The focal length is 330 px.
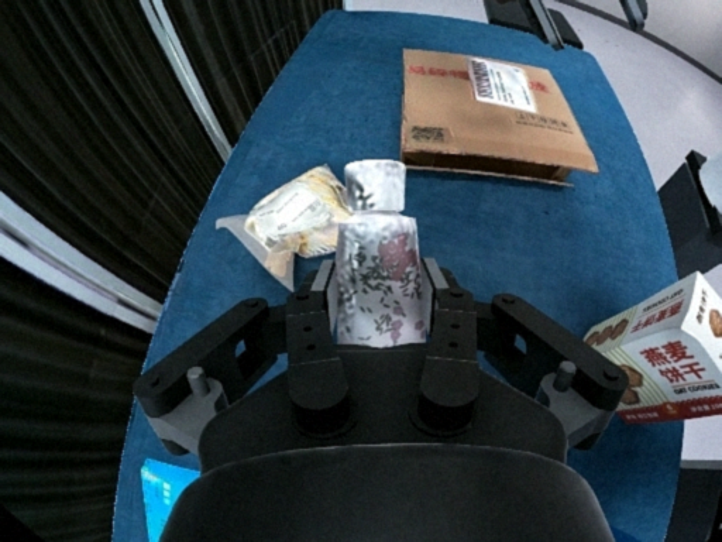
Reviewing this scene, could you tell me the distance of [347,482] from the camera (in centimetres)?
2.6

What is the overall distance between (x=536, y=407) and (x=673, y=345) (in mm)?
177

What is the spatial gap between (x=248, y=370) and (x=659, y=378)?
0.276 metres

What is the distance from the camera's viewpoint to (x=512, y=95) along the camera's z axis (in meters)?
0.303

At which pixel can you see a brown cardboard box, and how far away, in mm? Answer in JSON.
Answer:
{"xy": [481, 106], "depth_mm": 296}

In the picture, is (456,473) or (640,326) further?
(640,326)

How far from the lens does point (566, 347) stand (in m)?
0.080

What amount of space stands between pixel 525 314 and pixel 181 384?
106 millimetres

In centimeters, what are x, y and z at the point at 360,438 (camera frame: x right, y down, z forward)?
(0.0, 3.3, 6.0)

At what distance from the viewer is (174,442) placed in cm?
7.3

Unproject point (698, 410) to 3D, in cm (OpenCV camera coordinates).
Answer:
(25.4, 10.5, 13.6)

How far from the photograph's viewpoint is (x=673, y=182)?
0.396 m

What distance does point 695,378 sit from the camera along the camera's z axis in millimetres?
131

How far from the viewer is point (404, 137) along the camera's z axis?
28.2 cm

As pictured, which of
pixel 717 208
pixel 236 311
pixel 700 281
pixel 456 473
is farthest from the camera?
pixel 717 208

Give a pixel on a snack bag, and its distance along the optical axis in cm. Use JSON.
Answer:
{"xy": [291, 226], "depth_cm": 27.6}

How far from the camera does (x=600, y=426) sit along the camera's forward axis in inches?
2.59

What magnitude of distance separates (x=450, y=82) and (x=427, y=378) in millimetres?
350

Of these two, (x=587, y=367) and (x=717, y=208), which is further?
(x=717, y=208)
